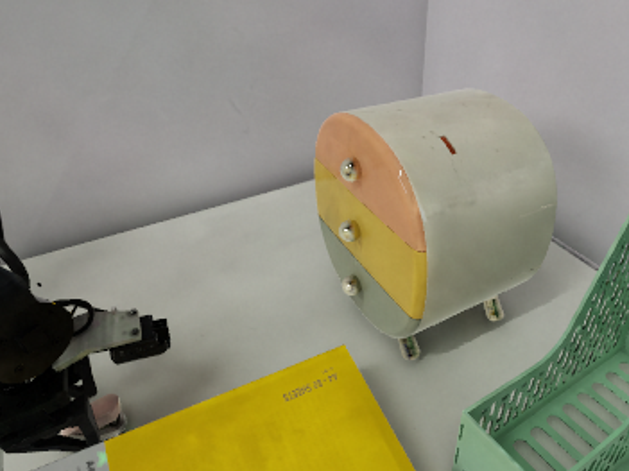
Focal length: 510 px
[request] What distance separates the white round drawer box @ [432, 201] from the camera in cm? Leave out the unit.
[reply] 43
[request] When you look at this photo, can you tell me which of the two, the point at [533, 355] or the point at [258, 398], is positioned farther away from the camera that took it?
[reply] point at [533, 355]
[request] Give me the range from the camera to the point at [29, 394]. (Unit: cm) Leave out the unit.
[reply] 43
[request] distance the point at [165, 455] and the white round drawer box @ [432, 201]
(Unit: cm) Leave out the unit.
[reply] 30
